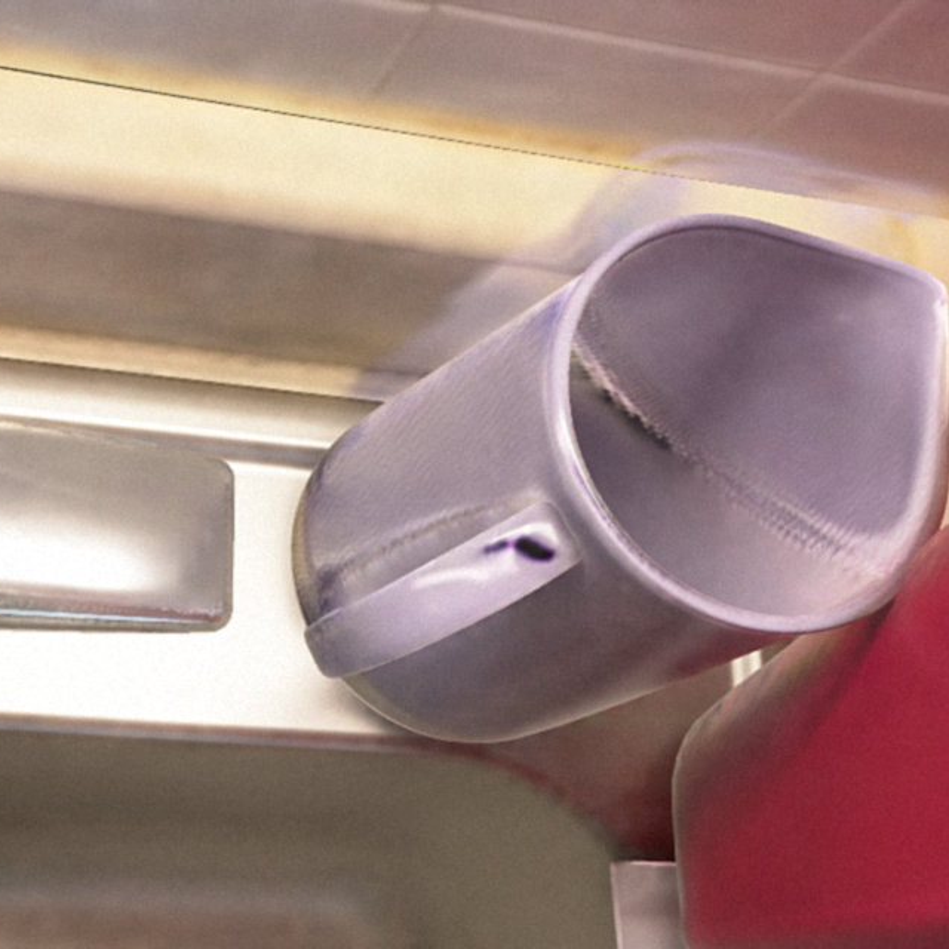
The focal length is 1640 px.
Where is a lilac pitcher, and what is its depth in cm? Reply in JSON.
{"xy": [605, 573], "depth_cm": 36.1}
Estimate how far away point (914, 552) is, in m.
0.369
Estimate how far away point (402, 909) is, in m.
0.609
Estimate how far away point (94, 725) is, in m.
0.473
